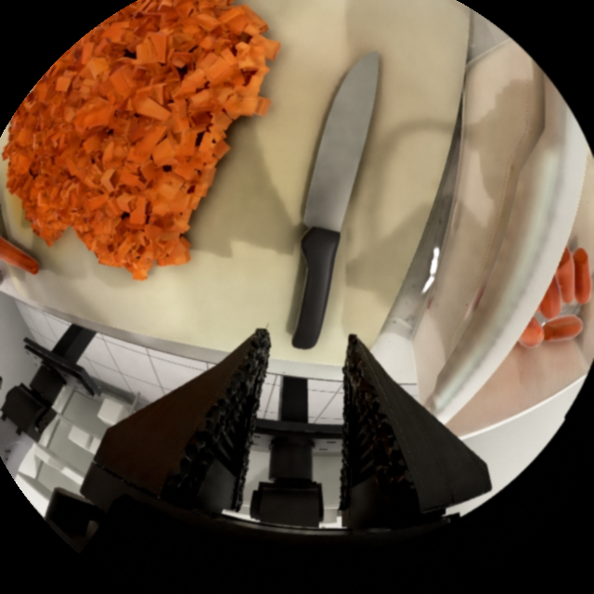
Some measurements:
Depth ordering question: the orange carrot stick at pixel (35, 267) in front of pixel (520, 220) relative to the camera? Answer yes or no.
no
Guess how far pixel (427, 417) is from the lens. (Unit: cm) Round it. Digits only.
5
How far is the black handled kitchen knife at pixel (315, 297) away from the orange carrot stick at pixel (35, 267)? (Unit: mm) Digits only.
273
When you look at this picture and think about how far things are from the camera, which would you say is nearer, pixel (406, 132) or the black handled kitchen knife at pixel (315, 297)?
pixel (406, 132)
